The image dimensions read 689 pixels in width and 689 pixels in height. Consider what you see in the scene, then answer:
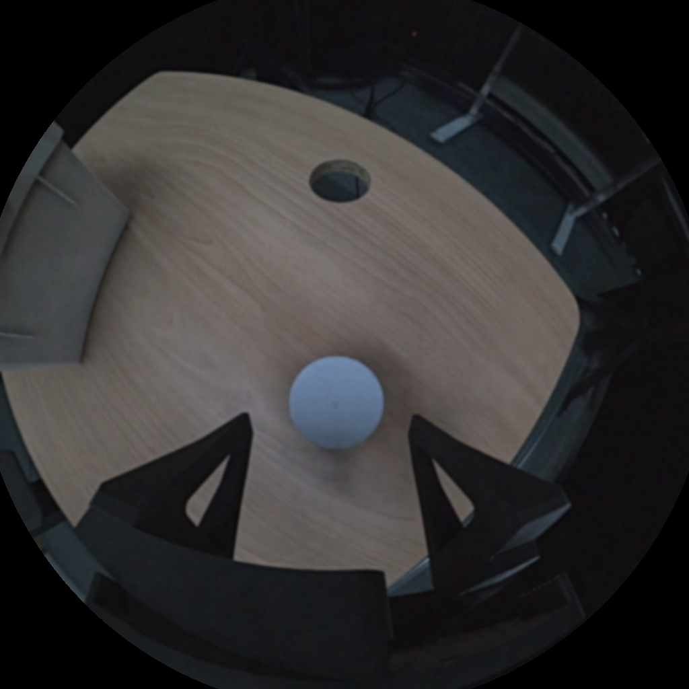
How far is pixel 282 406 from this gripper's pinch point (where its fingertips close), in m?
0.054

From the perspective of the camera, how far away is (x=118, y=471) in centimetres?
14.2

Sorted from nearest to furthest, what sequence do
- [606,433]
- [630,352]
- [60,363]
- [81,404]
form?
1. [60,363]
2. [81,404]
3. [630,352]
4. [606,433]

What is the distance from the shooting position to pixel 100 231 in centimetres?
12.7

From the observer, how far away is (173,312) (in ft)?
0.509

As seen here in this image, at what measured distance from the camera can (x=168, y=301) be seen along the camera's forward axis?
0.510ft

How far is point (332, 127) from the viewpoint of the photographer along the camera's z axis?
0.566ft

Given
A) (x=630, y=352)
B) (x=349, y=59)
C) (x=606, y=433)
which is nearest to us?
(x=630, y=352)

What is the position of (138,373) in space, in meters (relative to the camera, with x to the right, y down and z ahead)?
(-0.160, 0.023, 0.150)

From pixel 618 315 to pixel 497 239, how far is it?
39.32 inches

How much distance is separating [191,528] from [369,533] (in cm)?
14.7

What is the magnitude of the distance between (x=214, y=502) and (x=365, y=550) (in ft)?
0.446

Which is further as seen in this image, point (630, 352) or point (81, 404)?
point (630, 352)

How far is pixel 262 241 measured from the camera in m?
0.162

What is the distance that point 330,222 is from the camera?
165 millimetres

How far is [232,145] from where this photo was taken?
167mm

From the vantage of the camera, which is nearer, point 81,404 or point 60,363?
point 60,363

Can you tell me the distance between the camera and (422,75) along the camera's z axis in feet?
2.818

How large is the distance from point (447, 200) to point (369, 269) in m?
0.095

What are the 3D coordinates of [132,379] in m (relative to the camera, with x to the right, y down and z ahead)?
(-0.168, 0.028, 0.150)

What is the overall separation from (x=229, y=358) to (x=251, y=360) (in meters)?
0.016

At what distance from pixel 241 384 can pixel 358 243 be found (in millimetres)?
123

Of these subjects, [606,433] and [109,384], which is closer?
[109,384]

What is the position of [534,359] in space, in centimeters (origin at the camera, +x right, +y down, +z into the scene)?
(15.5, 1.2, 16.6)

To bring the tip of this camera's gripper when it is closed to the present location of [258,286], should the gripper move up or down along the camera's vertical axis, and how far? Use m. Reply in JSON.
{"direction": "up", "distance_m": 0.076}

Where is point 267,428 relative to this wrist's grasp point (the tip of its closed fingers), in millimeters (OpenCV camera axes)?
(-44, 17, 41)

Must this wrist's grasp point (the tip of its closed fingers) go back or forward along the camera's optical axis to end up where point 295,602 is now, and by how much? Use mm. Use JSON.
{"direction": "back", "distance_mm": 88}
